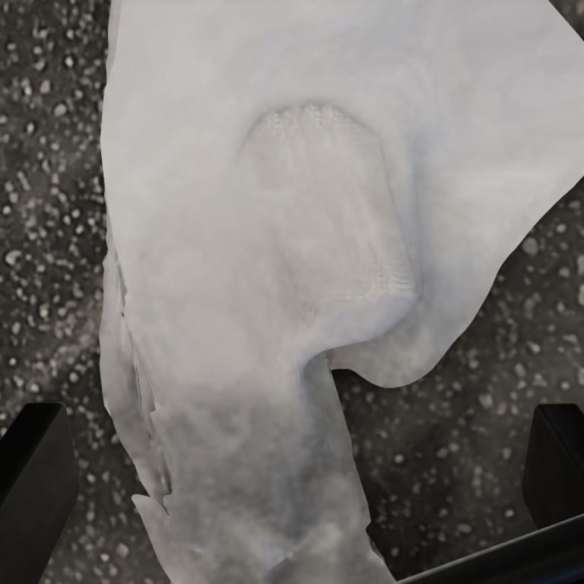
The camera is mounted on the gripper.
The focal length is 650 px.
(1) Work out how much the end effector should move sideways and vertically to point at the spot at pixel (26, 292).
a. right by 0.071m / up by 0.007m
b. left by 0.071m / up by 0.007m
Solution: b
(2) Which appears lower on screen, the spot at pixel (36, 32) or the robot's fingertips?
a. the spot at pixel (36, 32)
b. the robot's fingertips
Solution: b
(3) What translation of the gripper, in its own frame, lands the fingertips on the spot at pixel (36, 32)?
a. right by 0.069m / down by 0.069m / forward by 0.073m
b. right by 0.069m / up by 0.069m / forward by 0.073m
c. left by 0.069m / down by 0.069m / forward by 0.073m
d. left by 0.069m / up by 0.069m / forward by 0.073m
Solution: d
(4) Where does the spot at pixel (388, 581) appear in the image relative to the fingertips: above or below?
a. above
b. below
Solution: b
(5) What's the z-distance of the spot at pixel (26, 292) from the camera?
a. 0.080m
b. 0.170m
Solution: b
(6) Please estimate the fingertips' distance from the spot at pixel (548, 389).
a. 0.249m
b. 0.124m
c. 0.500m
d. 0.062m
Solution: d
